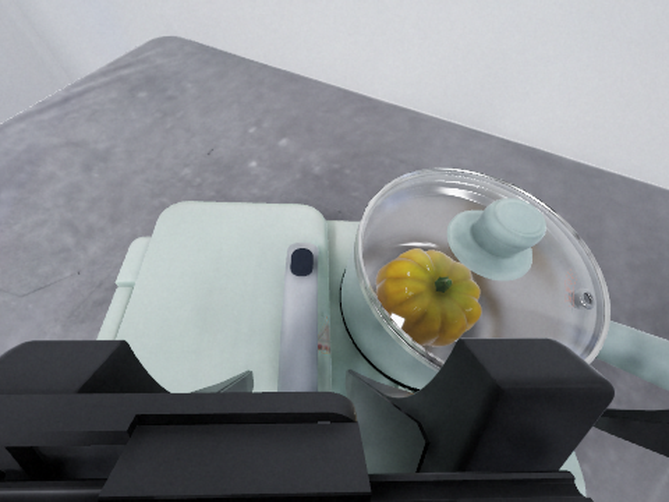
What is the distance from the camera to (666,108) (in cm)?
40.4

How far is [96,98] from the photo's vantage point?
0.44m

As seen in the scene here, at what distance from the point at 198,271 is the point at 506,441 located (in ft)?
0.73

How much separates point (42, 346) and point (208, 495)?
40mm

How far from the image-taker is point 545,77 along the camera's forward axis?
418mm

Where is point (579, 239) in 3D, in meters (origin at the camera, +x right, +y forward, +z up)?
(0.164, 0.203, 0.008)

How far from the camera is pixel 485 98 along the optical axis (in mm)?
464

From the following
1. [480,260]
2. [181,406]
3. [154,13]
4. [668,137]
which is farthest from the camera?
[154,13]

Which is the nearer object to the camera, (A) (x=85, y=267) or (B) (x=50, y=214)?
(A) (x=85, y=267)

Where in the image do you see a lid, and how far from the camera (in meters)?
[464,257], 0.165 meters

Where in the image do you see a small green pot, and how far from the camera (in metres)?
(390, 345), 0.171 metres

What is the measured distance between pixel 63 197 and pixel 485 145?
65.8 cm

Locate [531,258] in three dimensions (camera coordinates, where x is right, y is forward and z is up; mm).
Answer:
(113, 171, -4)

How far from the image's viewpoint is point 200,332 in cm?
19.0

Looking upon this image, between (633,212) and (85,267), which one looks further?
(633,212)

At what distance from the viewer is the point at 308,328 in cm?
16.5

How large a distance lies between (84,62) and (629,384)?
4.563ft

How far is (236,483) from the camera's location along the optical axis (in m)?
0.03

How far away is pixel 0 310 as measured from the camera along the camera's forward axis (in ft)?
0.83
